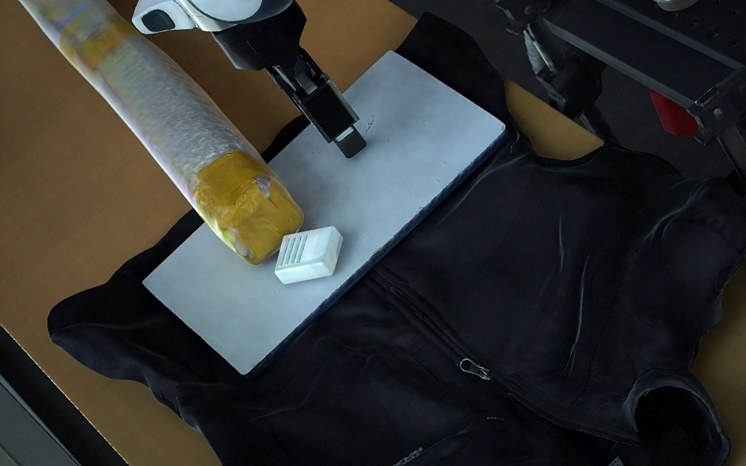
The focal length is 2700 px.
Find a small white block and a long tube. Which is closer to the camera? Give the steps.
Small white block: pixel (299, 254), depth ≈ 221.7 cm
Long tube: pixel (106, 46), depth ≈ 251.0 cm
Comparison: 221.7 < 251.0
Closer to the camera: small white block
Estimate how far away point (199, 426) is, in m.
2.127
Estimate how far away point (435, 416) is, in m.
2.023
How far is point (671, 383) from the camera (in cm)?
188.0
